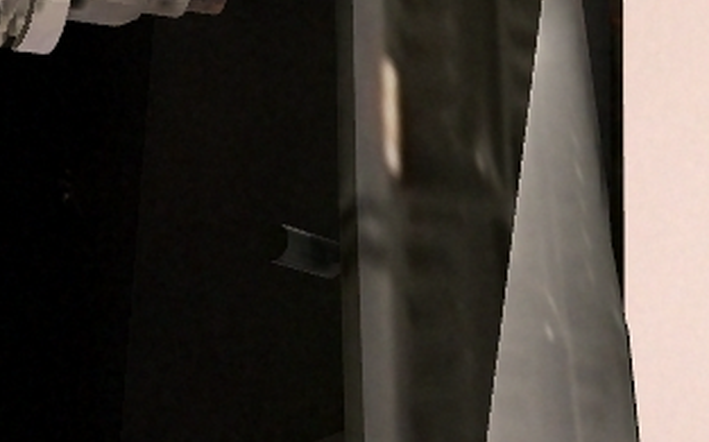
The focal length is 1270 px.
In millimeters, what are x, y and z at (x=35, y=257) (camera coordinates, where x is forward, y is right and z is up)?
(664, -162, -18)

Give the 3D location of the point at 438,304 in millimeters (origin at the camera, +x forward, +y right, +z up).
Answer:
(208, 14, -14)

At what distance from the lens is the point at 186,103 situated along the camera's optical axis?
70.6cm

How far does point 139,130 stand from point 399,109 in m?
0.529

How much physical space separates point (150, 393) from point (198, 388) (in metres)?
0.034

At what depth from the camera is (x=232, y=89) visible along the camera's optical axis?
0.686 m

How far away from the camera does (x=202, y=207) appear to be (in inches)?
26.73

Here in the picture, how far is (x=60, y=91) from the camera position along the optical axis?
0.691m

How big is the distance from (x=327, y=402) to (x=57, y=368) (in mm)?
152

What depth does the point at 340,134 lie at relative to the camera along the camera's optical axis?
200 mm

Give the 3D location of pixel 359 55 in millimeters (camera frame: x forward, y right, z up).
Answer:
(202, 1, 26)

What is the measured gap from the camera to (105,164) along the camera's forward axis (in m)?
0.702

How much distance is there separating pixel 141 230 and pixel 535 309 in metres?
0.463

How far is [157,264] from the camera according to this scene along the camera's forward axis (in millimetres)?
691

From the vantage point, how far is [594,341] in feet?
0.954

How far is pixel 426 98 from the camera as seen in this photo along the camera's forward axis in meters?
0.215
